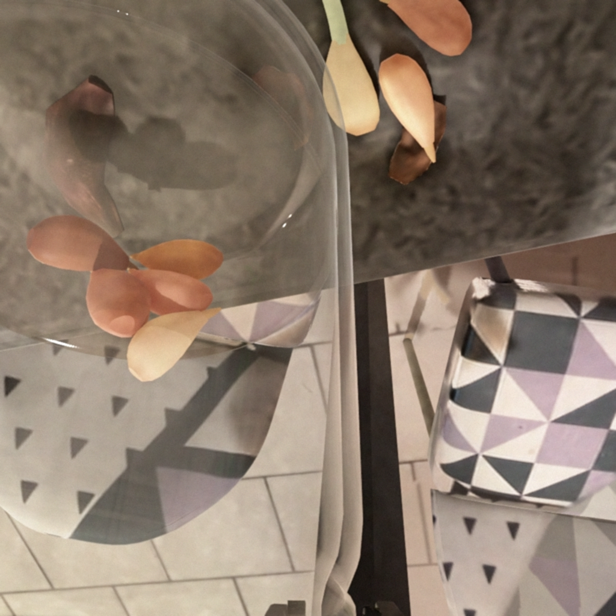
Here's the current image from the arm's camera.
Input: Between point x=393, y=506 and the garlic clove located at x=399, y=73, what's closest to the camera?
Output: The garlic clove located at x=399, y=73 is in front.
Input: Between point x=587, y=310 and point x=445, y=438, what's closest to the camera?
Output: Point x=587, y=310 is in front.
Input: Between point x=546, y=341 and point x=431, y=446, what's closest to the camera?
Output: Point x=546, y=341 is in front.
